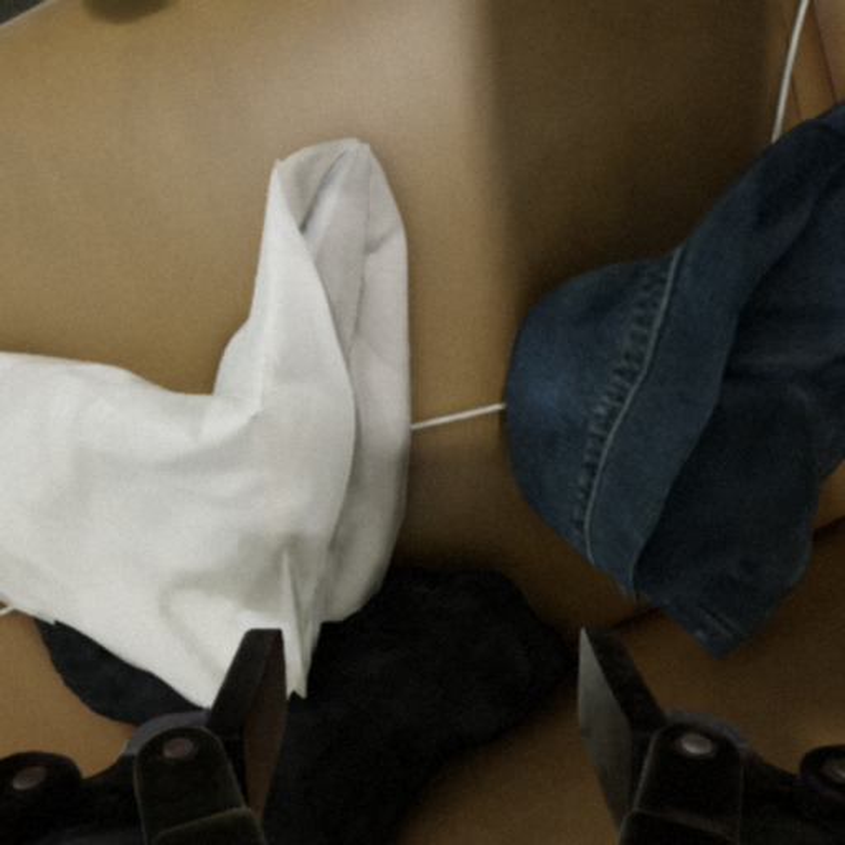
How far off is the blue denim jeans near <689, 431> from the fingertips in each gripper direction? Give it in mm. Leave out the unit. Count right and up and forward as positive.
[121, 7, 199]
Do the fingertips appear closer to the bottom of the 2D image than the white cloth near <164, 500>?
yes
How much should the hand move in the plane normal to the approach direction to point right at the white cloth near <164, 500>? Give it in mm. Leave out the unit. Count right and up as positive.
[-126, -29]
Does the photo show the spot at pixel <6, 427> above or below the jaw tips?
above
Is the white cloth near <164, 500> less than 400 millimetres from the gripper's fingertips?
yes
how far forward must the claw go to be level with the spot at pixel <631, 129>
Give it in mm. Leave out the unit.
300
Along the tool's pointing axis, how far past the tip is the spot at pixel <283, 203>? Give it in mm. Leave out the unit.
196
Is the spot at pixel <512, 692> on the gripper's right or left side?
right
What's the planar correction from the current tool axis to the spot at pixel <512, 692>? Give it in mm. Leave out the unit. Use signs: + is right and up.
[54, -176]
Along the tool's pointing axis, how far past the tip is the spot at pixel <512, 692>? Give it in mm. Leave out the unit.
286
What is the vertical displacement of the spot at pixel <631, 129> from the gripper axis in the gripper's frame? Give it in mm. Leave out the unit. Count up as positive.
157
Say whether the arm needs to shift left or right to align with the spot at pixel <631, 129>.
right
